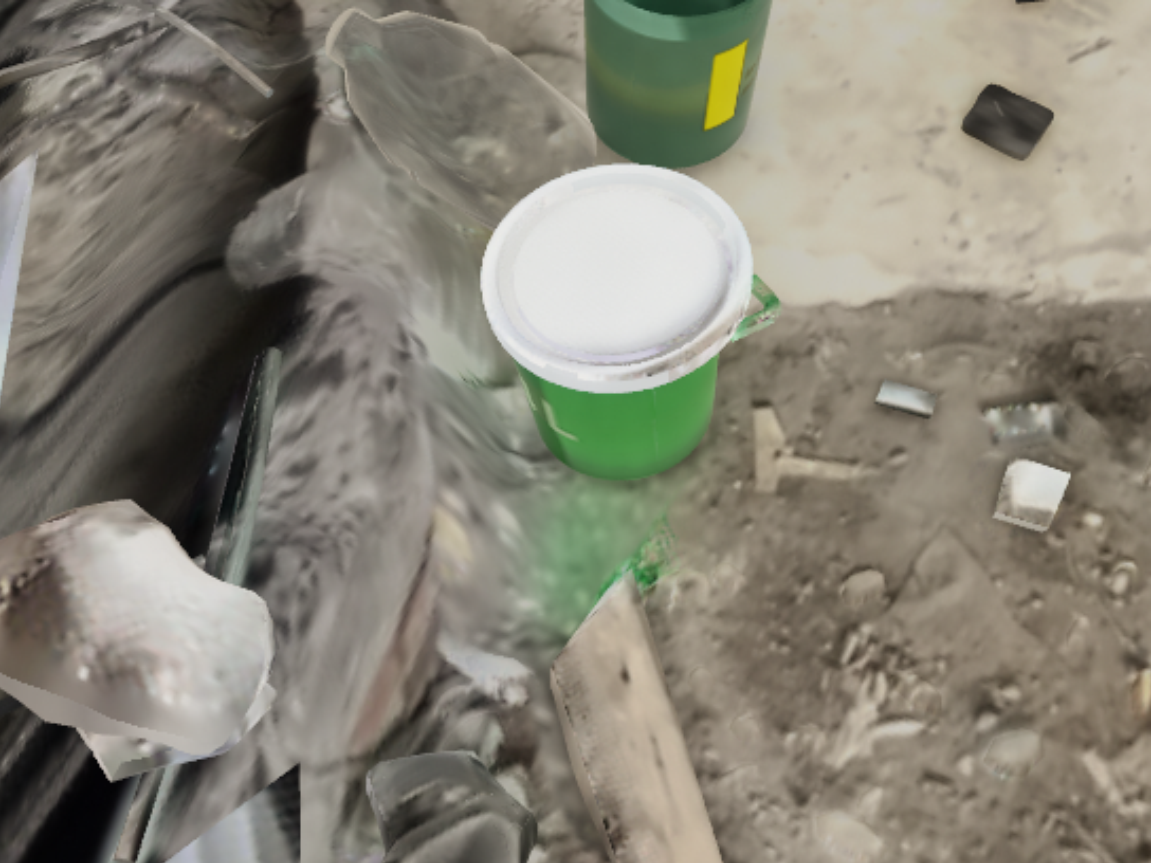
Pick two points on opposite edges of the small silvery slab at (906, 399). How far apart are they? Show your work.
Actual size ≈ 4.8 cm
Edge pixels: (880, 391), (932, 407)
Size in the image = √((932 - 880)² + (407 - 391)²) = 54 px
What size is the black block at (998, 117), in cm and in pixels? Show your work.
Actual size ≈ 7.3 cm
Edge pixels: (973, 104), (1040, 138)
Size in the image = √((1040 - 973)² + (138 - 104)²) = 75 px
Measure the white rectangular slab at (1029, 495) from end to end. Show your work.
Actual size ≈ 5.8 cm
Edge pixels: (1020, 526), (1040, 465)
Size in the image = √((1040 - 1020)² + (526 - 465)²) = 64 px
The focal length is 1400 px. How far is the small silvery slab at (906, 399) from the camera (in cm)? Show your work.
Distance from the camera = focal length · actual size / size in the image = 1400 · 4.8 / 54 = 124.4 cm
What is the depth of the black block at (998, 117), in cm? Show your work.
Distance from the camera = focal length · actual size / size in the image = 1400 · 7.3 / 75 = 136.3 cm
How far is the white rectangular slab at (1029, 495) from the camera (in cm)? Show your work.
Distance from the camera = focal length · actual size / size in the image = 1400 · 5.8 / 64 = 126.9 cm
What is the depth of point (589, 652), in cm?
110.4
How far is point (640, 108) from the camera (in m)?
1.297
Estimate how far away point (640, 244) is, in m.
1.122
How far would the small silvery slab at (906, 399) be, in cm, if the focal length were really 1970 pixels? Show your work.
Distance from the camera = focal length · actual size / size in the image = 1970 · 4.8 / 54 = 175.1 cm
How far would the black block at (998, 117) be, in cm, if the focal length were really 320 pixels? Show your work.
Distance from the camera = focal length · actual size / size in the image = 320 · 7.3 / 75 = 31.1 cm
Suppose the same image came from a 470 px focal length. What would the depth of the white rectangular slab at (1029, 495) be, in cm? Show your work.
Distance from the camera = focal length · actual size / size in the image = 470 · 5.8 / 64 = 42.6 cm
